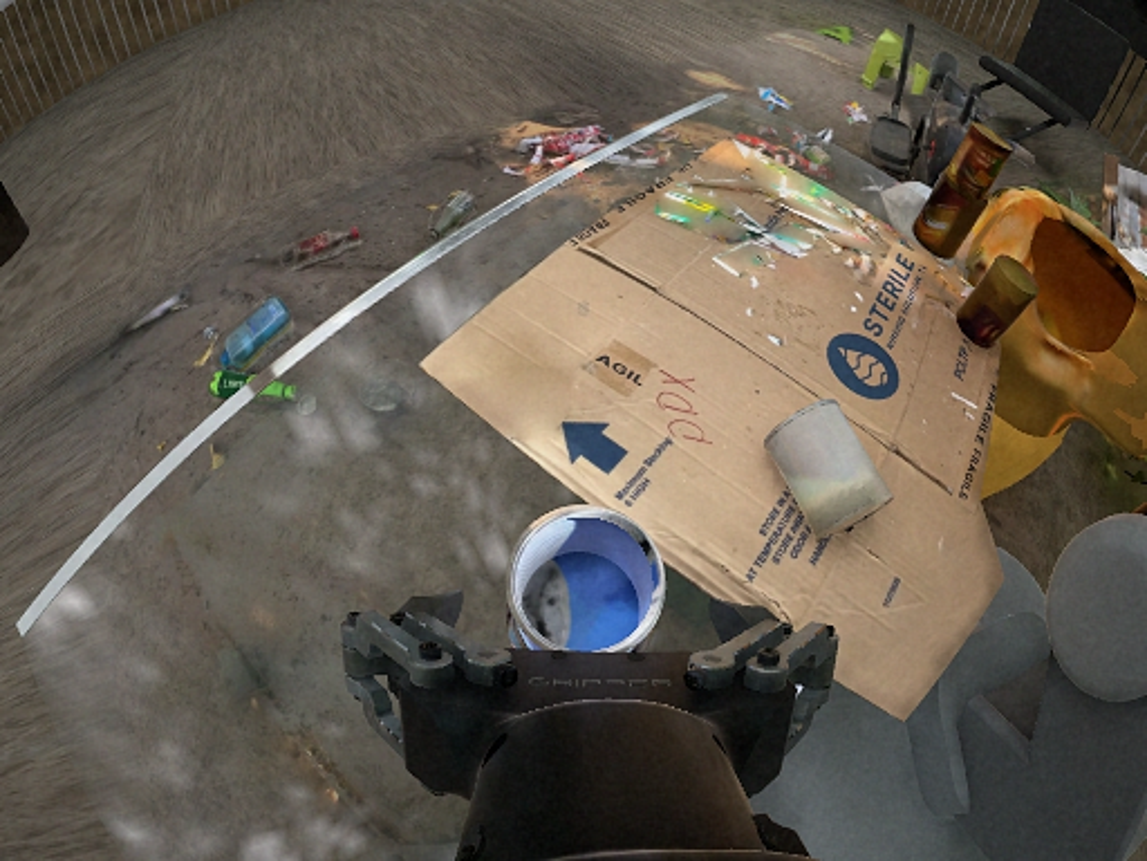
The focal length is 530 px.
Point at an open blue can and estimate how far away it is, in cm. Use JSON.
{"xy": [599, 570], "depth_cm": 28.0}
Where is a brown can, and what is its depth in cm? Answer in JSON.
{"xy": [989, 317], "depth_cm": 50.0}
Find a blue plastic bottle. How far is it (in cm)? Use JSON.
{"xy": [234, 344], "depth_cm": 99.9}
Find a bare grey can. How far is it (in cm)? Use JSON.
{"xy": [809, 471], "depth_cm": 37.9}
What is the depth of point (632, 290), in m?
0.532
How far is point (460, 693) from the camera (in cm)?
10.4
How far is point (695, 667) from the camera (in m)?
0.110
